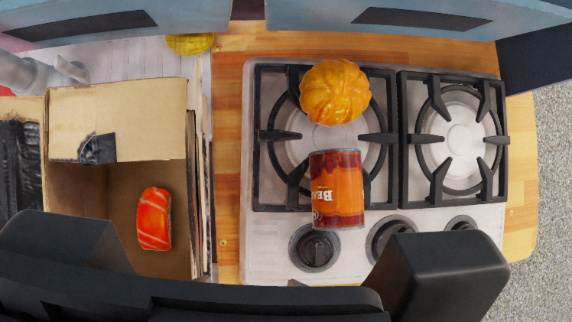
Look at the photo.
Left or right of the gripper: the orange can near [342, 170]?
Right.
Can you tell me how I should move the hand, sideways, vertically and forward or back, to get to the orange toy pumpkin? I need it in centimeters.
6.8 cm to the right / 5.2 cm up / 15.8 cm forward.
In the approach direction, what's the distance between the fingertips and the stove knob near [313, 249]? I need it in centimeters.
Approximately 12.1 cm.
In which lateral direction, left or right, does the stove knob near [313, 249] sit relative to the gripper?
Right.
